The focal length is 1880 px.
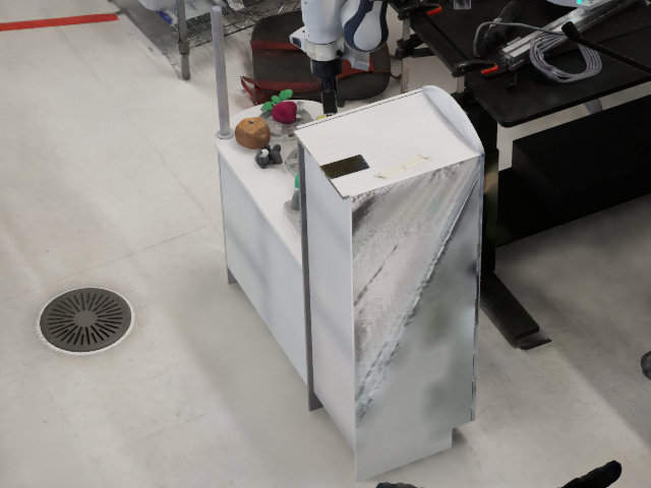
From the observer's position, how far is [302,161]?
3.917 metres

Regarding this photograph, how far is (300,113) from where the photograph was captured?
4523 mm

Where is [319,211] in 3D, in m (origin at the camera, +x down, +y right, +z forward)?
(-0.067, -0.012, 3.930)

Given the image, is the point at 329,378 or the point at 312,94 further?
the point at 312,94

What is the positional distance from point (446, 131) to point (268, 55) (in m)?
1.604

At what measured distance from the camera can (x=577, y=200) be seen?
479.8cm

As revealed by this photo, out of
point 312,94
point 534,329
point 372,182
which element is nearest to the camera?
point 372,182

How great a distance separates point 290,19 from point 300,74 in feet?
0.626

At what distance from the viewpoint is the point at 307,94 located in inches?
207.78

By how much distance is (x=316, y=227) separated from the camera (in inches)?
156.63

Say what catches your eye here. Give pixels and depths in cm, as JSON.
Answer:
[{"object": "plush beet", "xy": [280, 109], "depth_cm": 445.2}, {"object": "brown plush", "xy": [245, 130], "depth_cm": 439.2}, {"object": "small grey toy animal", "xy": [275, 157], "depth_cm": 436.7}]

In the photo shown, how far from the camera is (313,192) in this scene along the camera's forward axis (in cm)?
392.8

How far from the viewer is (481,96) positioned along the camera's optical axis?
13.599ft

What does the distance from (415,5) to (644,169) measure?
0.867 metres

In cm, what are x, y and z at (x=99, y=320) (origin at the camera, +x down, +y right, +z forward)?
(18.9, -55.8, 464.7)

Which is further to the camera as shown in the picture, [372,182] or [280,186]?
[280,186]

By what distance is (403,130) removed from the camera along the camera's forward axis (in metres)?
3.847

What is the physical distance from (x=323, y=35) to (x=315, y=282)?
1.861ft
